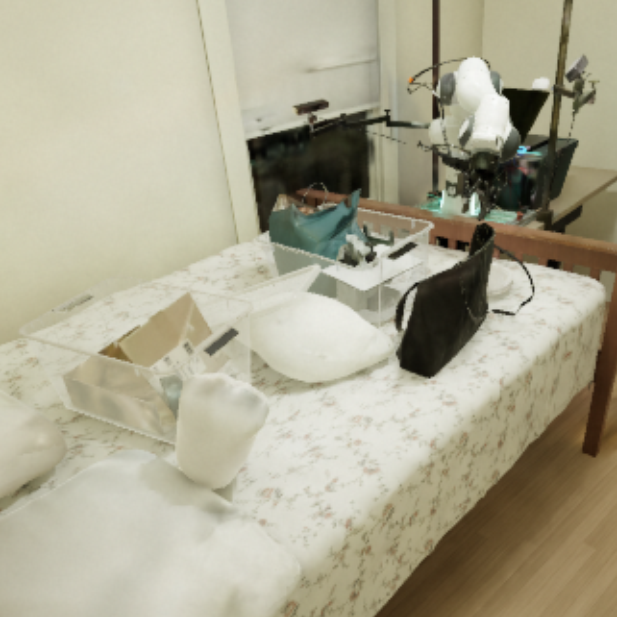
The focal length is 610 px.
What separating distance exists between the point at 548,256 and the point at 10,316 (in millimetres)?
2050

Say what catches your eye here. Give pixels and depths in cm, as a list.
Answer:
- white pillow (339, 337): 174.3 cm
- white bag (229, 439): 125.5 cm
- clear storage bin (74, 375): 165.5 cm

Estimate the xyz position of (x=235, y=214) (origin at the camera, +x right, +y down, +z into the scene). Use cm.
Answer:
(-32.7, -41.0, 290.4)

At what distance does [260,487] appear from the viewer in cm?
136.8

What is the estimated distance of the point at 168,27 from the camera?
8.212ft

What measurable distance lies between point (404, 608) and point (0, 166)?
204.2 centimetres

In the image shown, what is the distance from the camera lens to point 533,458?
8.102ft

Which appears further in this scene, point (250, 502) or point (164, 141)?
point (164, 141)

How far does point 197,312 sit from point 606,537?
1.64m

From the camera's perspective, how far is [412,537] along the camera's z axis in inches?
58.98

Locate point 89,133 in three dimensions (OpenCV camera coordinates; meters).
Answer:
(-0.806, -0.627, 2.403)

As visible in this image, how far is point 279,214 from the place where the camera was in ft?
7.22

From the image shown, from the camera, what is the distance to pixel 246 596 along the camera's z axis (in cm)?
106.4

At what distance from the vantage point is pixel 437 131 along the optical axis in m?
2.46

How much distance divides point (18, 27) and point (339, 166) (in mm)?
1634

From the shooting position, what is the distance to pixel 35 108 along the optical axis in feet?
7.42

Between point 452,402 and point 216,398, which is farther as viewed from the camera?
point 452,402
